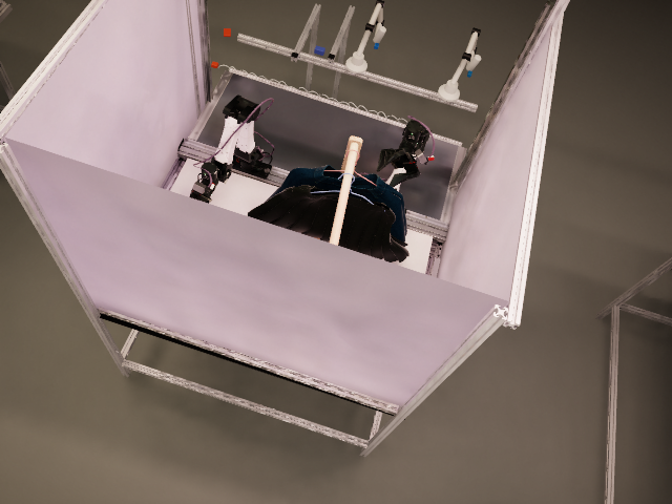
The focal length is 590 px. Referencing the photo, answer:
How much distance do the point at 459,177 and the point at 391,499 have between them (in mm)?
1506

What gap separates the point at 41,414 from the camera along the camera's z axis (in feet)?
8.751

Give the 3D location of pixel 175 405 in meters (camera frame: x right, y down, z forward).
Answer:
(-0.757, 0.727, 2.768)

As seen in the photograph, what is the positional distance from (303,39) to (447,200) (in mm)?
1147

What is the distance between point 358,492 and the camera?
2.696m

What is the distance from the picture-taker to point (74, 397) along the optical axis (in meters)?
2.722

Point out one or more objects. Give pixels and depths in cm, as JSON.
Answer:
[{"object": "wooden clothes rack", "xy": [338, 222], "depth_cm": 177.9}]

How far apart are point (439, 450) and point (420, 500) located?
0.249m

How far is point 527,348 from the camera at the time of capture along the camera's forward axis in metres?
3.174

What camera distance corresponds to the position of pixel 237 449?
2.712 metres

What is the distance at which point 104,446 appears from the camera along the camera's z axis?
2638mm

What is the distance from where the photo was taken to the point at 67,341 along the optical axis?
284.2cm

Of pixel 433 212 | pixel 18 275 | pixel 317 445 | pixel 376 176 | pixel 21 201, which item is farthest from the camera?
pixel 18 275

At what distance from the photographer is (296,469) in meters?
2.706

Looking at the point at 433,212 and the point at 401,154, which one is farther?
the point at 433,212

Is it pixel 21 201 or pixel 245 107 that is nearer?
pixel 21 201

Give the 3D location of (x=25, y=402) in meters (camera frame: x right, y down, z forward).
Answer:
(-1.421, 0.690, 2.682)

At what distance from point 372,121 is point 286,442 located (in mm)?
1568
